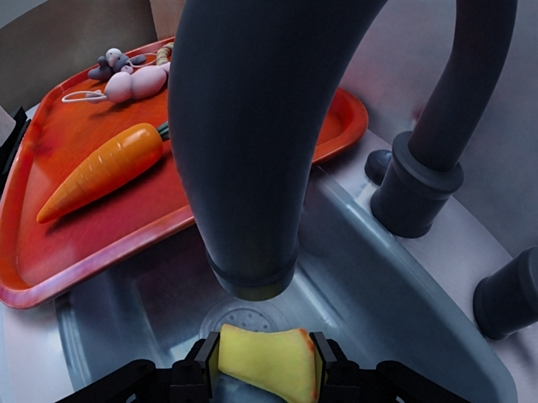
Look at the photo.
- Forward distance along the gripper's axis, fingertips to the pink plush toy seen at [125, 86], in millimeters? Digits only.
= 60
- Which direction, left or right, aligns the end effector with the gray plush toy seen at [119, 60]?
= left
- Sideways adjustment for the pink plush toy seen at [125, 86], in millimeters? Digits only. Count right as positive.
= -141
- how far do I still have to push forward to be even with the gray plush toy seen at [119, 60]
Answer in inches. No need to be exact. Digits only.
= 5
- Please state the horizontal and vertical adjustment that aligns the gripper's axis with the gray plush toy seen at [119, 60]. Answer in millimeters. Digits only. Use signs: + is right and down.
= [-210, -295]
